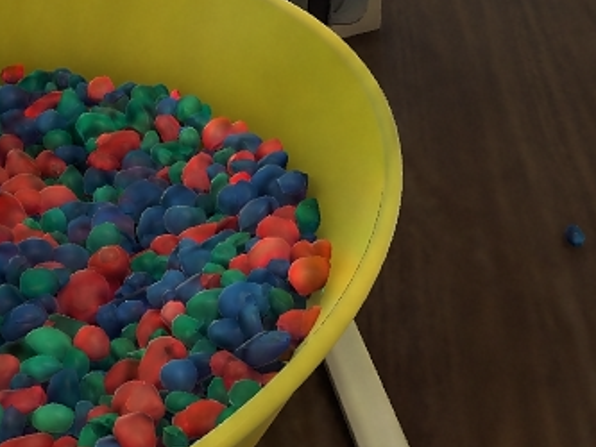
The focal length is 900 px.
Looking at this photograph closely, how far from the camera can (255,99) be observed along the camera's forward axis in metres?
0.20

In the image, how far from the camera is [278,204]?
17.9 centimetres

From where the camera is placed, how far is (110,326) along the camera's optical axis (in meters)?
0.17

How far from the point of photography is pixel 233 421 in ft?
0.35

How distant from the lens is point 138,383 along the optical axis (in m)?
0.14

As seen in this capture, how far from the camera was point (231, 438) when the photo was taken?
0.349 ft

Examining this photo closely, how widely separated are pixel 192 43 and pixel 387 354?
8.6 centimetres

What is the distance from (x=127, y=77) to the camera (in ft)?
0.73

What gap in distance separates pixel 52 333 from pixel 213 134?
6.5 centimetres

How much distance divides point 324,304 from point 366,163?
28 mm

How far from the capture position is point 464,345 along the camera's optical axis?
0.681 ft

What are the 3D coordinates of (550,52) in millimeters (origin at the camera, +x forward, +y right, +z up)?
(315, 89, 60)

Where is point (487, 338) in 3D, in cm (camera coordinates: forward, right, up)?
(20.9, 4.5, -2.7)

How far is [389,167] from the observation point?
0.15 m

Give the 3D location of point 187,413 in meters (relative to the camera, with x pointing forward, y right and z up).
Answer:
(0.139, -0.017, -0.030)

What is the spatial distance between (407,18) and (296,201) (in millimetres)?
175

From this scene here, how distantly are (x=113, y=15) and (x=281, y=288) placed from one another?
9.7cm
